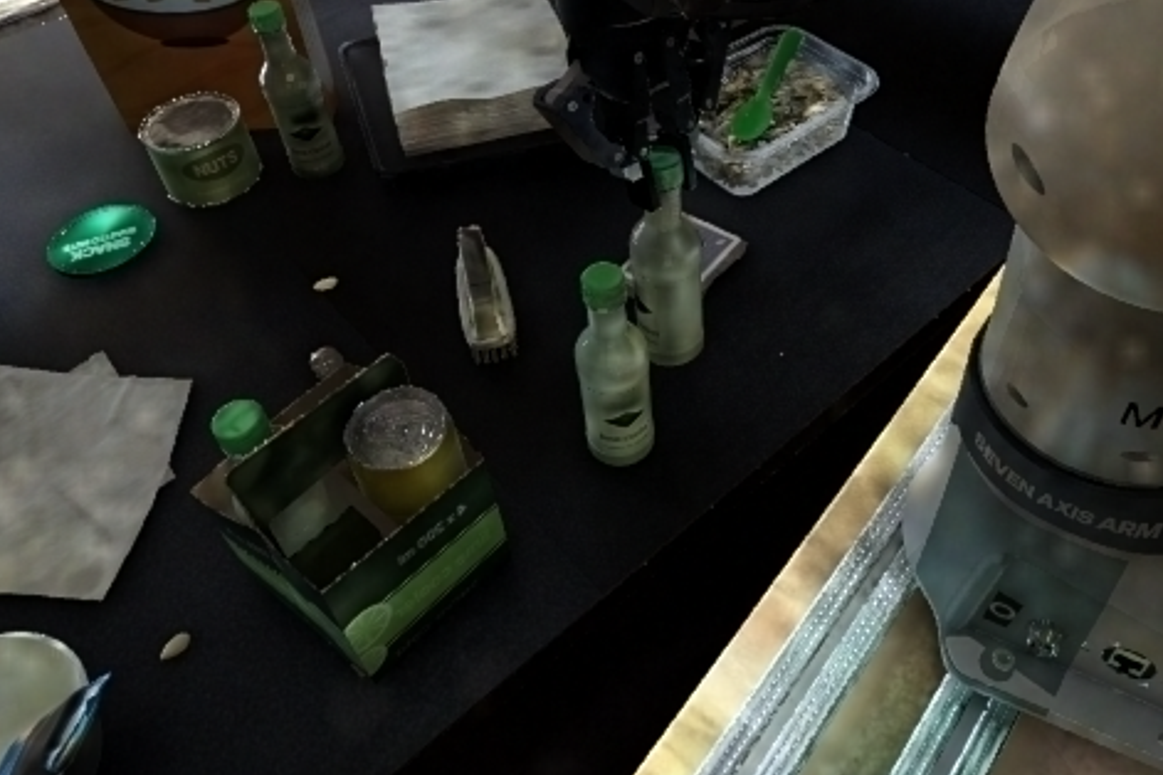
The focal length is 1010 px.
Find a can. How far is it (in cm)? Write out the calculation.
Location: (413, 447)
Edge pixels: (365, 402), (439, 493)
Size in the image = √((439 - 365)² + (493 - 402)²) = 117 px
Real size ≈ 6.5 cm
Distance = focal length · real size / size in the image = 1010 · 6.5 / 117 = 56.1 cm
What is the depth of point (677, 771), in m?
0.516
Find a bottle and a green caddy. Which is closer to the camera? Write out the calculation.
Bottle: pixel (628, 440), depth ≈ 67.8 cm
Green caddy: pixel (369, 573), depth ≈ 53.7 cm
Compare the depths: 53.7 < 67.8
Answer: green caddy
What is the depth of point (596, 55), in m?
0.540
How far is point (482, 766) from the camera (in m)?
0.844
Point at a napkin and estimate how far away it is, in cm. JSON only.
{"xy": [90, 484], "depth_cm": 68.6}
